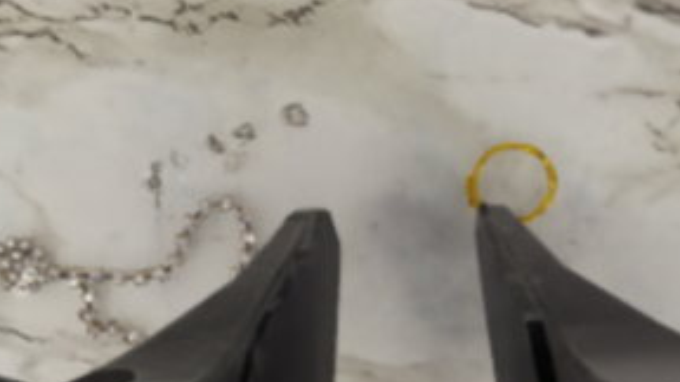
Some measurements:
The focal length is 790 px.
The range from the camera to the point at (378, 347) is 190 millimeters.
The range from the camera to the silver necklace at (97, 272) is 186 millimeters.
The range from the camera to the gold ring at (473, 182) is 172 millimeters.
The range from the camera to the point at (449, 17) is 164 millimeters.
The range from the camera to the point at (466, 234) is 179 millimeters.
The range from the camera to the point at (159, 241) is 186 millimeters.
